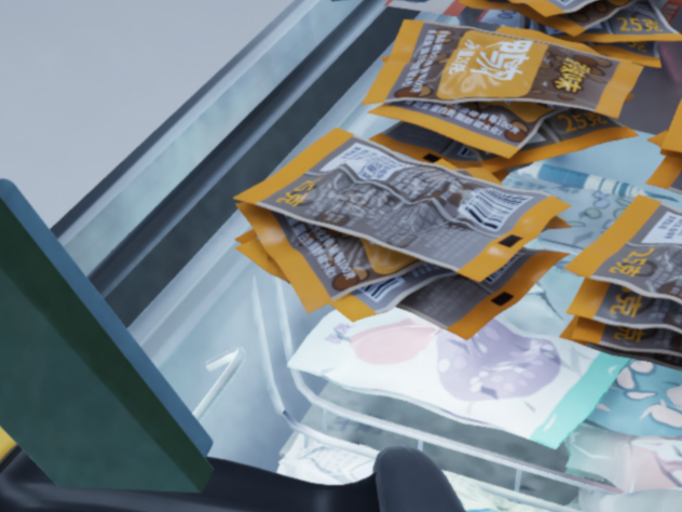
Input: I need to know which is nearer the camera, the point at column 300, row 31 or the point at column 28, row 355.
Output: The point at column 28, row 355
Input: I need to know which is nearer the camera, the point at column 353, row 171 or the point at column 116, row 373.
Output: The point at column 116, row 373
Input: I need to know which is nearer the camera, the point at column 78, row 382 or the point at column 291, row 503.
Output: The point at column 78, row 382
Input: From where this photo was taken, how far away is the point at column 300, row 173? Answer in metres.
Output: 0.806 meters
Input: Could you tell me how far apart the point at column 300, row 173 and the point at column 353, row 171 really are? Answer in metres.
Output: 0.025 meters
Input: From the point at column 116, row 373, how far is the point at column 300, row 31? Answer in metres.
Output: 0.798 meters
